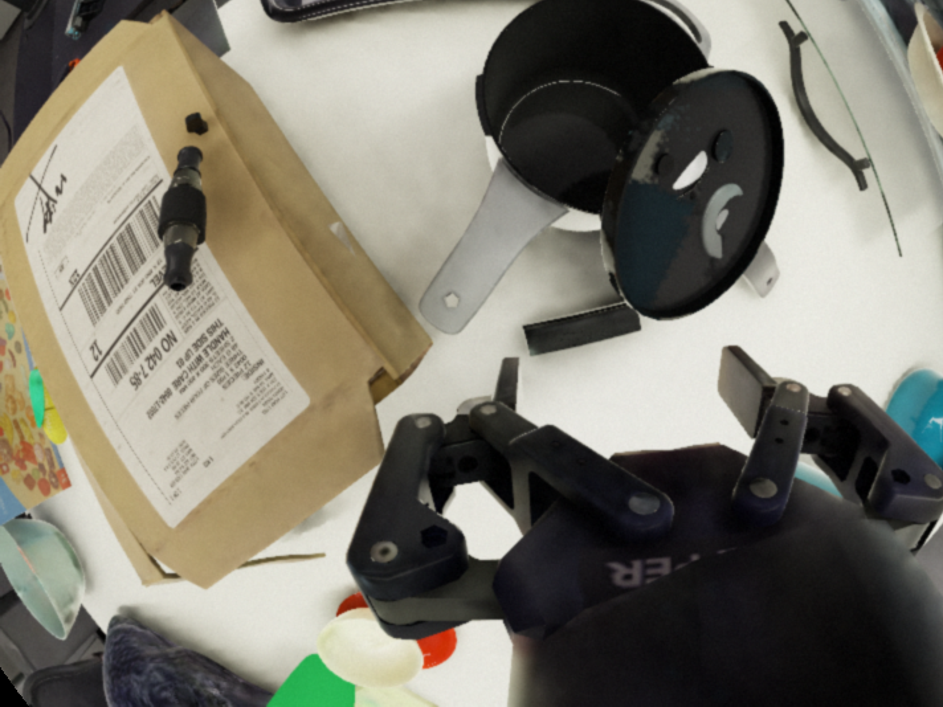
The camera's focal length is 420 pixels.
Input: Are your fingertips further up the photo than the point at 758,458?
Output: Yes.
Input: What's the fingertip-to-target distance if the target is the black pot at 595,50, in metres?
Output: About 0.177 m.
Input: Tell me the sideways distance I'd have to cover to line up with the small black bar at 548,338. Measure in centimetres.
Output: 2.8 cm to the left.
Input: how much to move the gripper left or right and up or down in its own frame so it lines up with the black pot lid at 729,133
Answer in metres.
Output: 0.051 m to the right, 0.099 m up.
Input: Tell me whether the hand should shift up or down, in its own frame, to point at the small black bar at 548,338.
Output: Down.
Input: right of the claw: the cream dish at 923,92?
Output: Yes.
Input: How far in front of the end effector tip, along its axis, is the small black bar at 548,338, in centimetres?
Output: About 6.2 cm.
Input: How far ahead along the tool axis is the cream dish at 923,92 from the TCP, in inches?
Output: About 3.7 in.
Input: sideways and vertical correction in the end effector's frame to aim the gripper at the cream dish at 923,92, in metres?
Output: 0.277 m to the right, 0.185 m up.
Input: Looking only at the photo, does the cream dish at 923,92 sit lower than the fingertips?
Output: No.
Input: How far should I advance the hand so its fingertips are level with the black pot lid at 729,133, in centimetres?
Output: About 2.5 cm.
